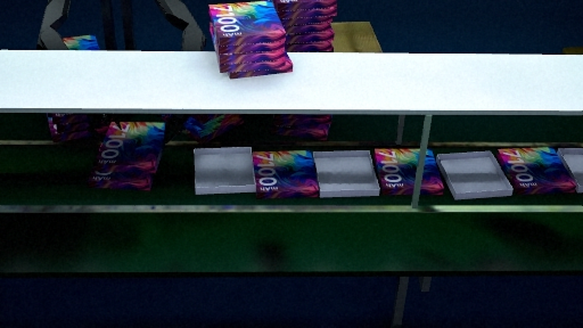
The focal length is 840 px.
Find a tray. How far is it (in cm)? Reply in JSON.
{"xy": [469, 179], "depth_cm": 367.2}
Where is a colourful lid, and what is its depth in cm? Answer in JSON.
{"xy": [540, 170], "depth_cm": 368.7}
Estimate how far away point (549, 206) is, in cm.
351.5
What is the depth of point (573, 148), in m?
3.83
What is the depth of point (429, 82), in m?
3.36
